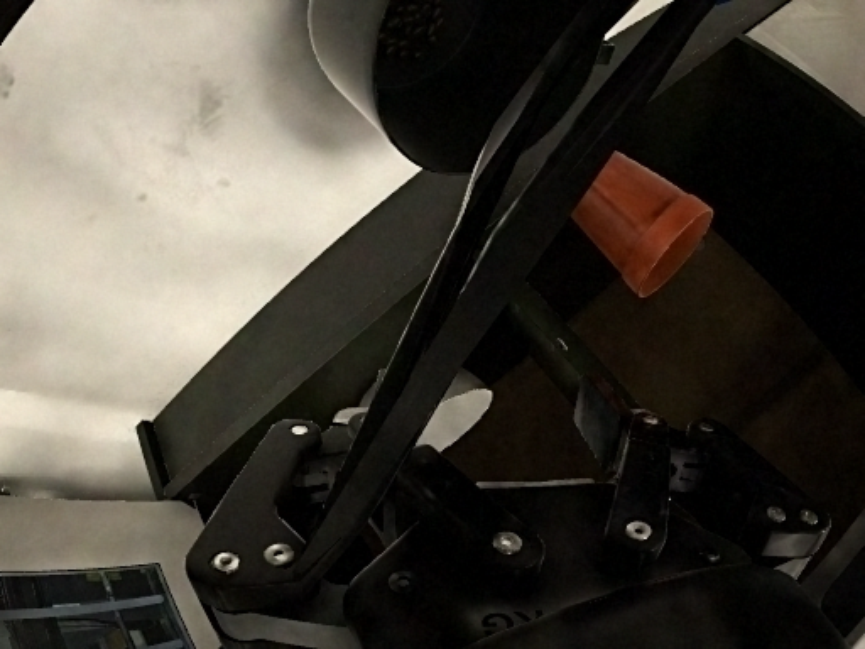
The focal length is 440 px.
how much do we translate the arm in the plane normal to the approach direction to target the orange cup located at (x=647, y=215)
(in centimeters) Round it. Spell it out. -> eleven centimetres right, seven centimetres up
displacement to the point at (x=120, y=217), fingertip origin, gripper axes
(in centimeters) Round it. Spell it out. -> nineteen centimetres left, seven centimetres up, five centimetres forward
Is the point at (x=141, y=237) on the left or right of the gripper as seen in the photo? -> left
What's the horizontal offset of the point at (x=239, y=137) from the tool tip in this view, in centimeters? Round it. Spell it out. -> twelve centimetres left
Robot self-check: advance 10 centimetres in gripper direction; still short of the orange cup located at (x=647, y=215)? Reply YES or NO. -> NO
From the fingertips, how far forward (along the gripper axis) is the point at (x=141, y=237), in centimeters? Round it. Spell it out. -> six centimetres
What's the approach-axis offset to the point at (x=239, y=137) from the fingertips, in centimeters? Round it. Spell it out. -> seven centimetres
